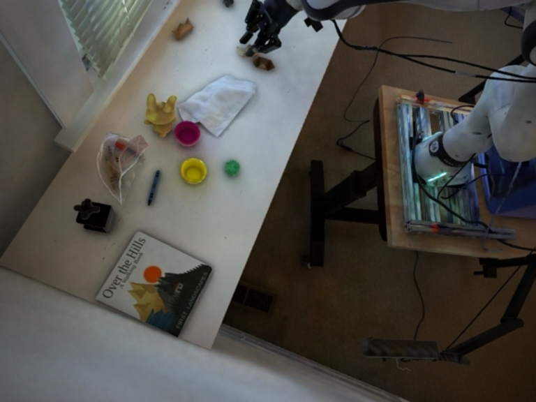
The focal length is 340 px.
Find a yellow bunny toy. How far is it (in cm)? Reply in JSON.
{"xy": [162, 112], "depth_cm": 73.8}
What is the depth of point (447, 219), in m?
1.192
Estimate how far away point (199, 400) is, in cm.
32.4
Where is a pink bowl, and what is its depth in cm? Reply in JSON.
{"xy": [184, 130], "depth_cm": 83.1}
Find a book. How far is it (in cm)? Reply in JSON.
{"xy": [146, 283], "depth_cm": 71.3}
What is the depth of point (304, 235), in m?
2.012
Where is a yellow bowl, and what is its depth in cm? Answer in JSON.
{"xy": [191, 176], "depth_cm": 80.6}
